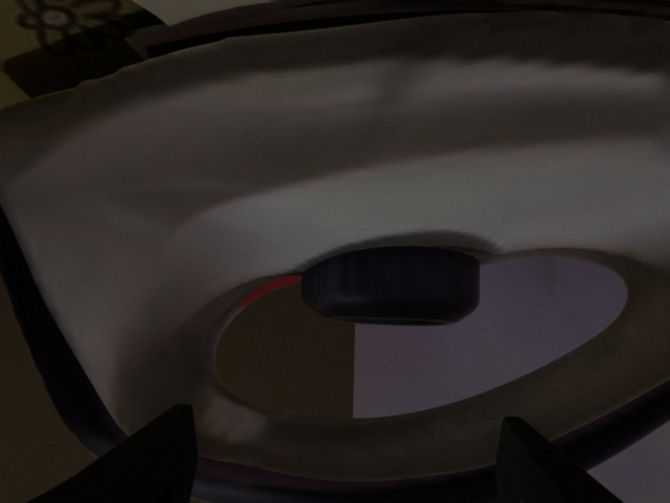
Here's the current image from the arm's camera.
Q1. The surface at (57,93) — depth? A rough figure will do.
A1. 15 centimetres

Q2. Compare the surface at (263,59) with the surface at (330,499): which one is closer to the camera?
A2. the surface at (263,59)

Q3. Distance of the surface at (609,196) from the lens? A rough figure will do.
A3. 15 centimetres

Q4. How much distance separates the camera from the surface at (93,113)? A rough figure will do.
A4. 15 centimetres

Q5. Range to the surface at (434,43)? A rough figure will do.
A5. 13 centimetres

